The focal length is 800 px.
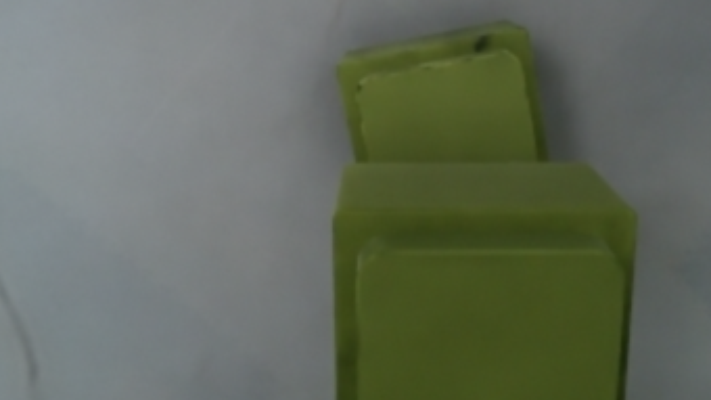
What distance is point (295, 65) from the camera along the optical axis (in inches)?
5.84

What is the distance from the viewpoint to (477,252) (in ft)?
0.258

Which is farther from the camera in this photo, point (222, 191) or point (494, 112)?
point (222, 191)

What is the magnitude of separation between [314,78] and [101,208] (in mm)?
49

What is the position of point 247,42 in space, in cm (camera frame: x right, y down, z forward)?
(-2.0, -2.9, 14.7)

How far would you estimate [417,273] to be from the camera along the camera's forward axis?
3.12 inches

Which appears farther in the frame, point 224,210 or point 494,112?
point 224,210

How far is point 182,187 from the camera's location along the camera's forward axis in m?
0.156

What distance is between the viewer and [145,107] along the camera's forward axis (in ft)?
0.498

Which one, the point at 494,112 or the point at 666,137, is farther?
the point at 666,137

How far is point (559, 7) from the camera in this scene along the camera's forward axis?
143 mm

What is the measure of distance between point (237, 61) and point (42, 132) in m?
0.040

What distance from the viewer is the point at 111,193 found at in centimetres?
15.7

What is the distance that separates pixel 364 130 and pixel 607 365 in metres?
0.058

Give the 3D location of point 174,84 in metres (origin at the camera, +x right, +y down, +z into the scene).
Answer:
(-0.034, -0.022, 0.150)

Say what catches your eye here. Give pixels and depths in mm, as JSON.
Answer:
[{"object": "long green toy brick", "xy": [459, 344], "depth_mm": 81}]

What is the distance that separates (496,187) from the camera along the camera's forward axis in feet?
0.294

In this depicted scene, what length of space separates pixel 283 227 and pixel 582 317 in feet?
0.282
